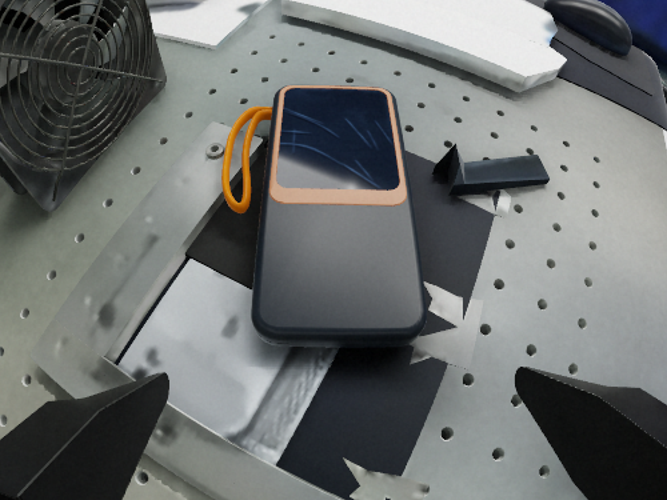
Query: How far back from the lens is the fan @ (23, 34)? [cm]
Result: around 14.6 cm
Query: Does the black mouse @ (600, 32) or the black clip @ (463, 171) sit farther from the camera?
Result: the black mouse
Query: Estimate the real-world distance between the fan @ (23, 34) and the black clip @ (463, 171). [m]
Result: around 0.245 m
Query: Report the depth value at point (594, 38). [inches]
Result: around 12.1 in
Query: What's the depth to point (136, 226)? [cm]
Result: around 17.8 cm
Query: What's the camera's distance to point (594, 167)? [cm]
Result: around 22.9 cm
